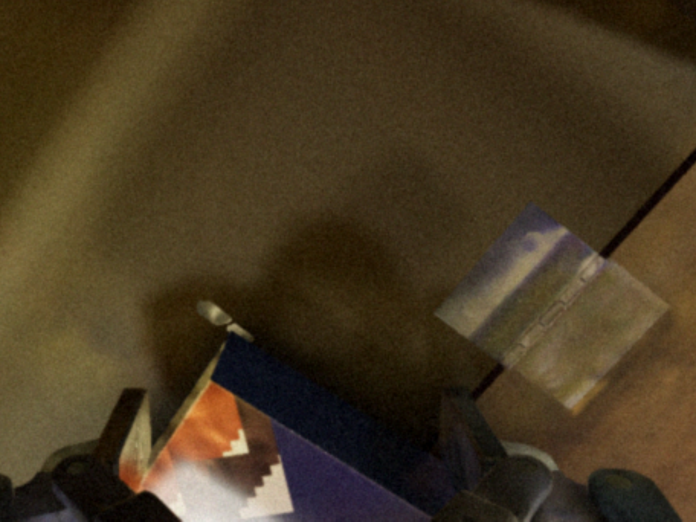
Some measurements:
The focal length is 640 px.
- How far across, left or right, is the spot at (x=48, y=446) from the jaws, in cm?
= left 8
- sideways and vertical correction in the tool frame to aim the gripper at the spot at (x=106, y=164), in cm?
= left 6 / up 7
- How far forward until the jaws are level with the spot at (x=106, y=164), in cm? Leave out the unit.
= 1
